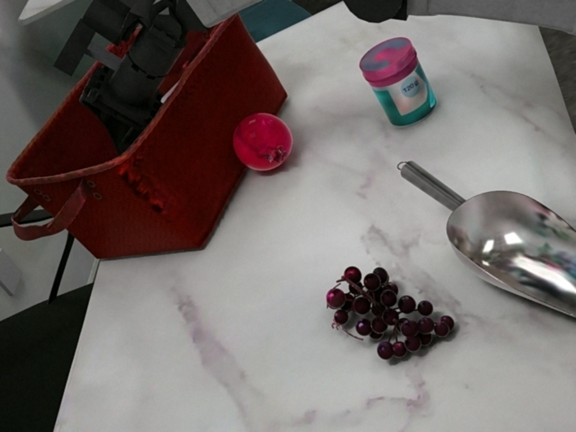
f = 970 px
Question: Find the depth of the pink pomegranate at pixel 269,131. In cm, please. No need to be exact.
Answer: 130 cm or so.

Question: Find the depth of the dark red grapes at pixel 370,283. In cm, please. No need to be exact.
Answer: 98 cm or so.

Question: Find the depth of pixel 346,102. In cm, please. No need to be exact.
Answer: 139 cm or so.

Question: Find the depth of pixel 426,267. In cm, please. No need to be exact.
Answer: 103 cm or so.

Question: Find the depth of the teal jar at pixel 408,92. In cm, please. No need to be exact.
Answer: 122 cm or so.

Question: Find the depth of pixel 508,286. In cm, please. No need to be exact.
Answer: 89 cm or so.

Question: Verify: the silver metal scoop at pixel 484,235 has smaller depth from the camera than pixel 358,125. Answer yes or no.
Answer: yes

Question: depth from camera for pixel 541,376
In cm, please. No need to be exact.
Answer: Close to 84 cm.

